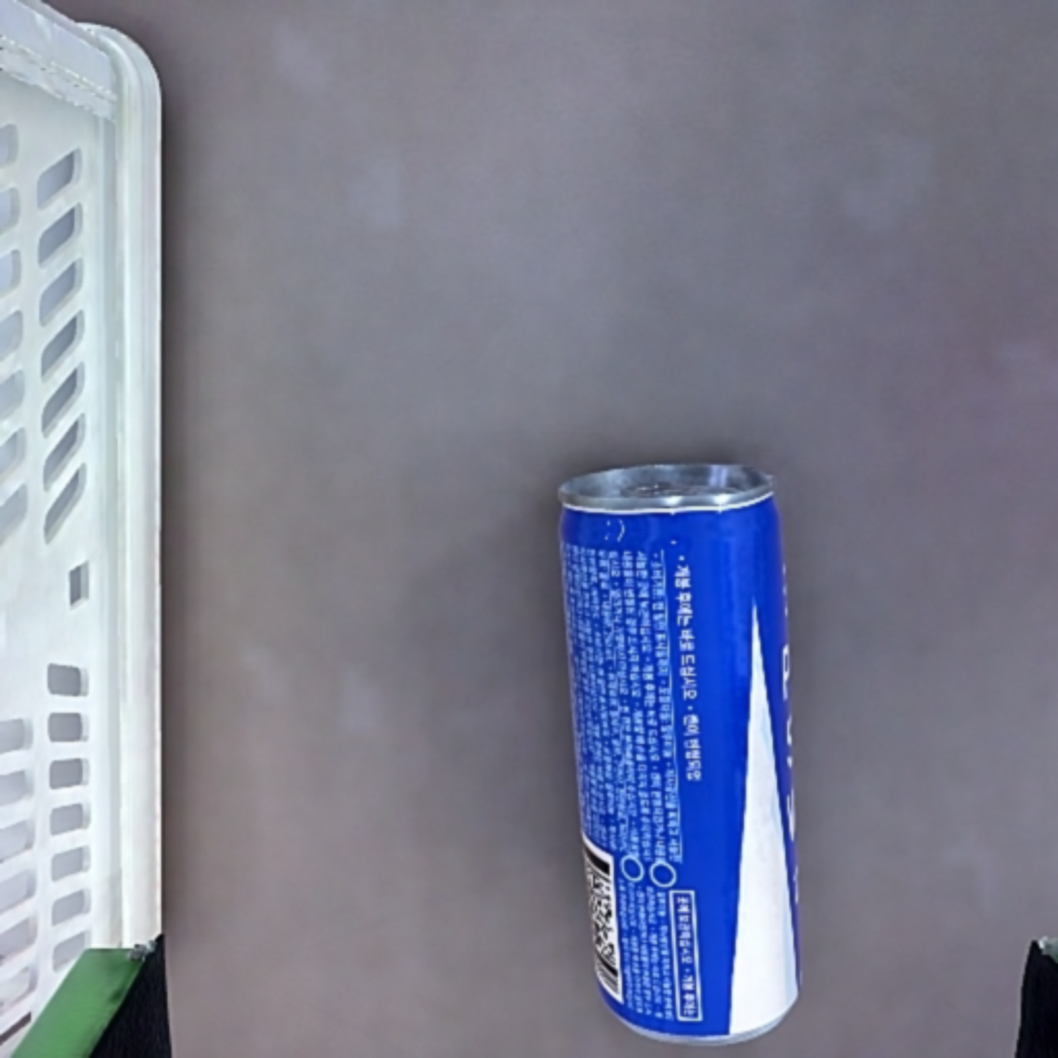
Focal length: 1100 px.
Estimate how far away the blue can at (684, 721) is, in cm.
26.1
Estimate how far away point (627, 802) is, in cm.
25.3
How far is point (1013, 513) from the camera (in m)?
0.287
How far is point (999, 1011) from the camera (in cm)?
31.6
